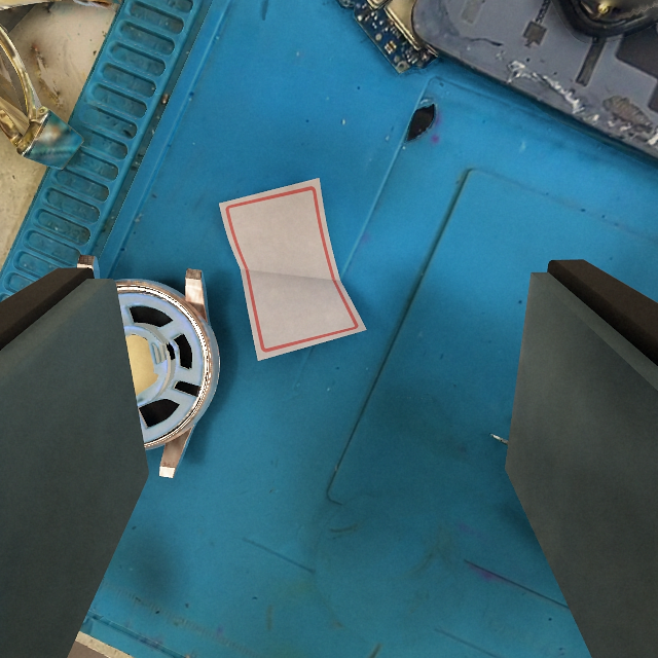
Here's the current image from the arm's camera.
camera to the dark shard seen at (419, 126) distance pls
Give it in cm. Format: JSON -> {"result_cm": 15.0}
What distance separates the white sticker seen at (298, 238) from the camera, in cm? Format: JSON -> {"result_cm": 15.1}
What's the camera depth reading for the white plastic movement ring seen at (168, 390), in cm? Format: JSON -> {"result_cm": 14.3}
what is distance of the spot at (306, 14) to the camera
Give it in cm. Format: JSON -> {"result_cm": 15.5}
